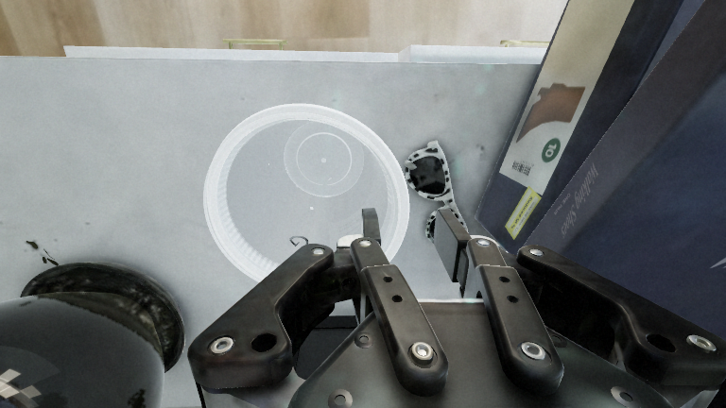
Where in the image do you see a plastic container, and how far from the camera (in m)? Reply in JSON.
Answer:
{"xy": [224, 251], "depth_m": 0.190}

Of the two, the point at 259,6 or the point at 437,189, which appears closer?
the point at 437,189

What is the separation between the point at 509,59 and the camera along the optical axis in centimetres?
50.3

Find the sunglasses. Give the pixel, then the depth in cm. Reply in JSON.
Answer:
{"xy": [424, 166], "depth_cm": 30.3}

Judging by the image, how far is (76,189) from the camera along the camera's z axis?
0.32 m

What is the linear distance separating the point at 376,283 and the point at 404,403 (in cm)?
3.2

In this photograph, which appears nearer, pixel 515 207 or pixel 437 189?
pixel 515 207

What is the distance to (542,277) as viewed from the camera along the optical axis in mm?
115

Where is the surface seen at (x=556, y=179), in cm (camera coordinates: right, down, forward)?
(14.0, -1.7, 22.3)

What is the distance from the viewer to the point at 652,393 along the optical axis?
0.07 meters

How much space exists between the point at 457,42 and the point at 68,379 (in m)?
0.94

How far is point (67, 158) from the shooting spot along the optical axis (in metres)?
0.30

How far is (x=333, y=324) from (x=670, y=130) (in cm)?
30.6

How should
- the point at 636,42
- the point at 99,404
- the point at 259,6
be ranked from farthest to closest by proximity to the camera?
the point at 259,6, the point at 99,404, the point at 636,42

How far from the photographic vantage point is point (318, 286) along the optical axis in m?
0.12

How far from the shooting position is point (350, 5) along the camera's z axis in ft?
2.57

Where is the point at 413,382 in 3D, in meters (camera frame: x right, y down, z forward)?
(0.011, 0.037, 0.064)

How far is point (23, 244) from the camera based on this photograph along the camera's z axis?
0.34 m

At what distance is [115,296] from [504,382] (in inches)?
16.66
